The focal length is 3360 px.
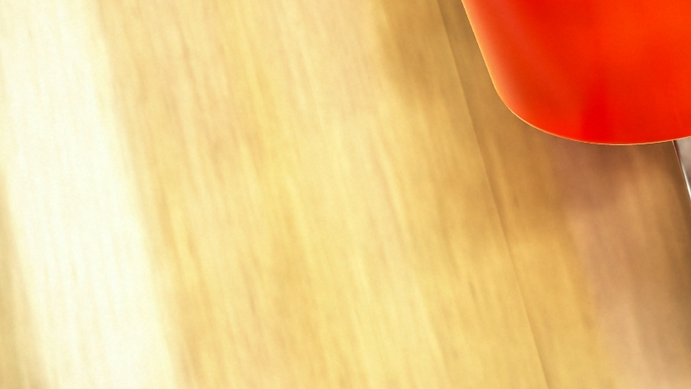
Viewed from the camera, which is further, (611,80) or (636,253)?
(636,253)

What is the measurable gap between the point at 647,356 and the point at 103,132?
11.7cm

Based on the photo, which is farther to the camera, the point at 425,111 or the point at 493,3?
the point at 425,111

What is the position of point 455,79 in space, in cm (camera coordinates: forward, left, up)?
(66.4, -2.2, 2.3)

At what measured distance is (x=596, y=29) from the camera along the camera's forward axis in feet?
1.870

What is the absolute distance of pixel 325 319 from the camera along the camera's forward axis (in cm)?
64.4

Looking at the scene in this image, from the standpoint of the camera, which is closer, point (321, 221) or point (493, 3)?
point (493, 3)

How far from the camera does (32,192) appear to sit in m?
0.660

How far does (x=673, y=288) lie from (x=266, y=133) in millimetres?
86

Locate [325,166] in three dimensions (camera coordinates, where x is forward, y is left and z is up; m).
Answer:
(0.658, 0.004, 0.006)

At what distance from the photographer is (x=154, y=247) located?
25.73 inches

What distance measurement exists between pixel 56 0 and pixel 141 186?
0.046 meters

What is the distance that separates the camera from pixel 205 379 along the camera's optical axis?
2.103 feet

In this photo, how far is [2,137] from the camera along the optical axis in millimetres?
666

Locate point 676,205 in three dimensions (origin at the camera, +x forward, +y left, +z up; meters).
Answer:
(0.649, -0.064, -0.002)

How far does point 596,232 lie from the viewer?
0.648m

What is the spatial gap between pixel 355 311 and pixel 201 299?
3.0cm

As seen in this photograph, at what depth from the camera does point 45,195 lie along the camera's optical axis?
0.660 meters

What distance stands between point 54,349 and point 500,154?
0.095m

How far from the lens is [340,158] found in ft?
2.160
